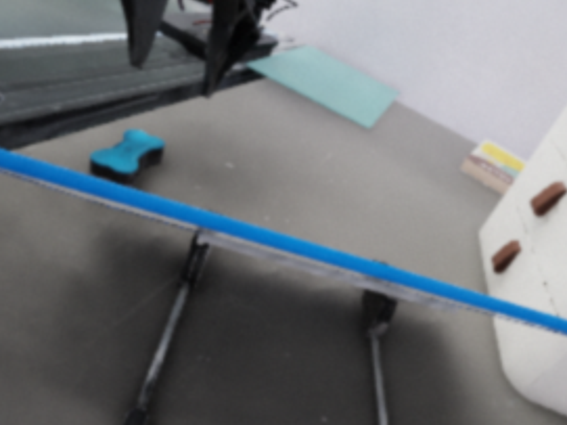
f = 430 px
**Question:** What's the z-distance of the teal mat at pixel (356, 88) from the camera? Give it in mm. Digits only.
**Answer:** 863

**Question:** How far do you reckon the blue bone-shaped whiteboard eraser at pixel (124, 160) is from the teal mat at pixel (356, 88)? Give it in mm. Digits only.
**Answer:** 577

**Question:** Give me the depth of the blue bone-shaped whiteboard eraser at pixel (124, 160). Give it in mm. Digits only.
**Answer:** 406

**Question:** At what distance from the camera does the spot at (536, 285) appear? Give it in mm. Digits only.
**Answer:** 350

